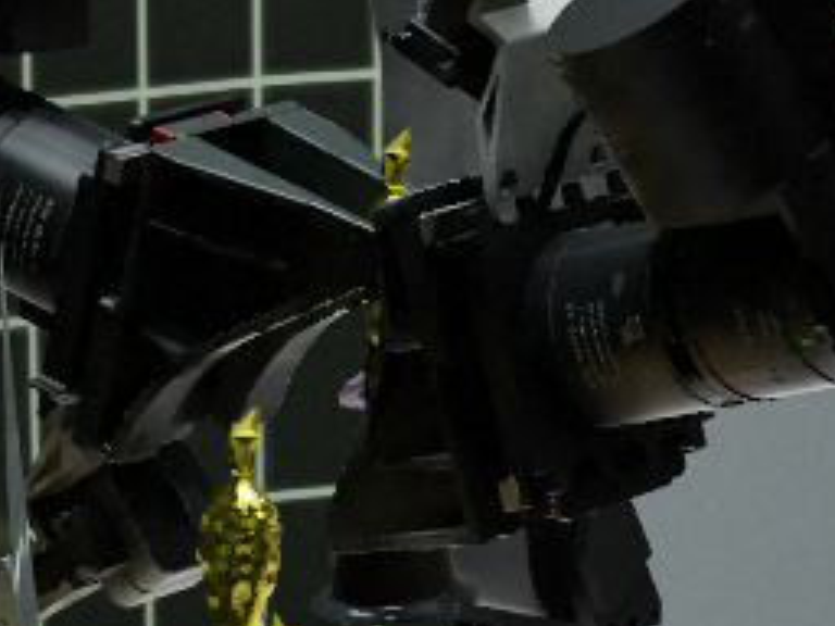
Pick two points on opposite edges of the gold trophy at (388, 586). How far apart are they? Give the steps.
Real span ~ 4.4 cm
Edge pixels: (330, 586), (475, 586)
Span in pixels = 475 - 330 = 145 px
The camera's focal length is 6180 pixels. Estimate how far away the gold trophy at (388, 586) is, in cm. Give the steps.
Distance = focal length * real span / span in pixels = 6180 * 4.4 / 145 = 187.5 cm
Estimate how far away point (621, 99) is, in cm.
165.2
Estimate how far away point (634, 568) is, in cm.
216.6
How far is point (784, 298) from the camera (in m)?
1.672
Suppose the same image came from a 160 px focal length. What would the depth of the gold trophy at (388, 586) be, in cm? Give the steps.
Distance = focal length * real span / span in pixels = 160 * 4.4 / 145 = 4.9 cm
